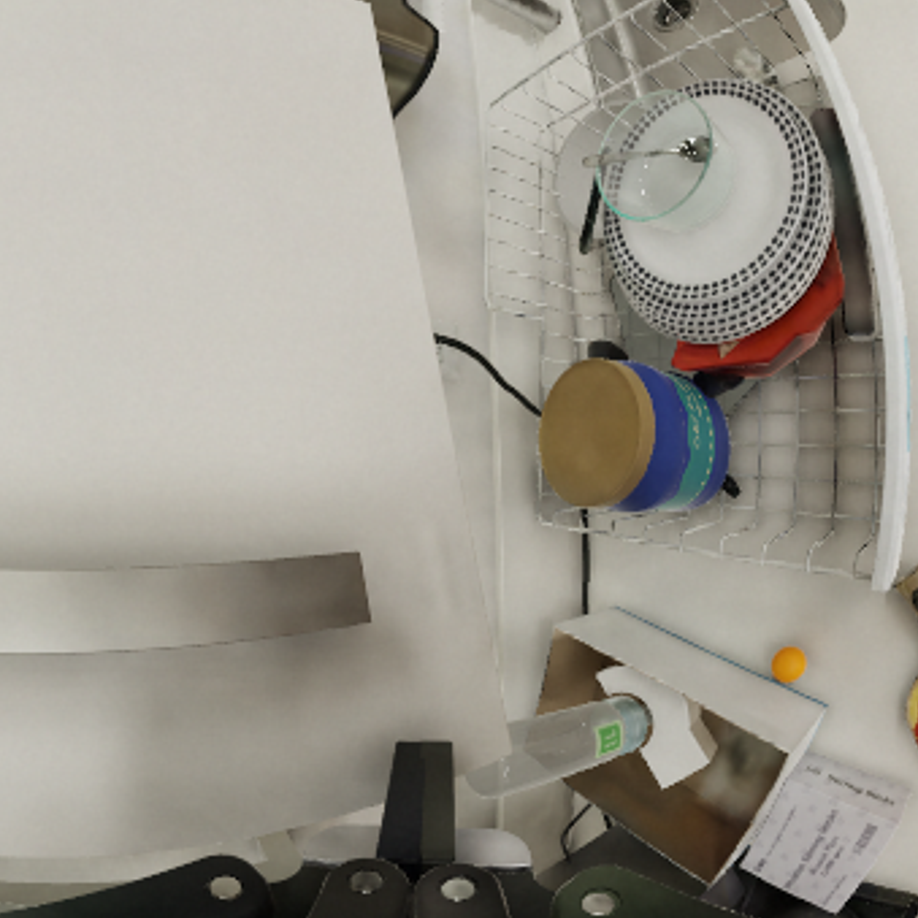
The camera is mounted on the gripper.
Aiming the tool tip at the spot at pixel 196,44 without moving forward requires 9.1 cm to the left and 22.2 cm up.
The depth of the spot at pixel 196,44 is 13.4 cm.
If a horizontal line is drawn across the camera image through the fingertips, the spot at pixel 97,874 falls below it.
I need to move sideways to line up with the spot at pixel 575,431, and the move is 13.2 cm to the right.
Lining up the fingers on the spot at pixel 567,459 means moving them 12.6 cm to the right and 5.5 cm up.
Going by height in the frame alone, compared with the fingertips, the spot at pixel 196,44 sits higher.
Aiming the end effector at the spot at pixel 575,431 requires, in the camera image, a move up.
